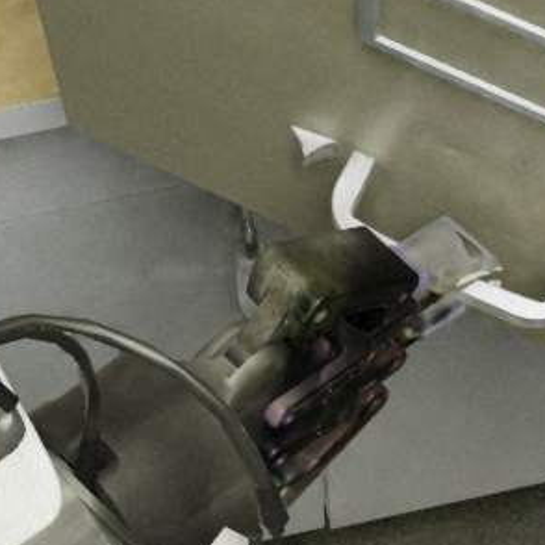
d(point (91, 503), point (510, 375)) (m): 0.9
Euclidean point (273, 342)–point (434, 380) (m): 0.9
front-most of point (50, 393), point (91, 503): point (91, 503)
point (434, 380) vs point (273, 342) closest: point (273, 342)
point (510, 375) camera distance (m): 1.7
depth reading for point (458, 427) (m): 1.7
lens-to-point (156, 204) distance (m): 1.3
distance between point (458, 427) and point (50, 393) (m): 0.3
